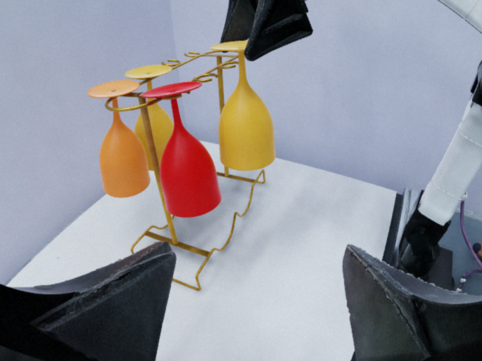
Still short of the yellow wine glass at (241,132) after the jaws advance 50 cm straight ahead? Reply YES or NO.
NO
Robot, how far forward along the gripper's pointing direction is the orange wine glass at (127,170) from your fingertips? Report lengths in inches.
Roughly 8.8 in ahead of the tips.
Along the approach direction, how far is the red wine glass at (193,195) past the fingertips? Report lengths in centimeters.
The red wine glass at (193,195): 17.5 cm.
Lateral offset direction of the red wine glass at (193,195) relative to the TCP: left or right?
The answer is left.
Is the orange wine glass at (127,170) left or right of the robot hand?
I'd say left.
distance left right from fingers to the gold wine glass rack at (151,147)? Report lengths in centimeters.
Best guess: 15.1 cm to the left.
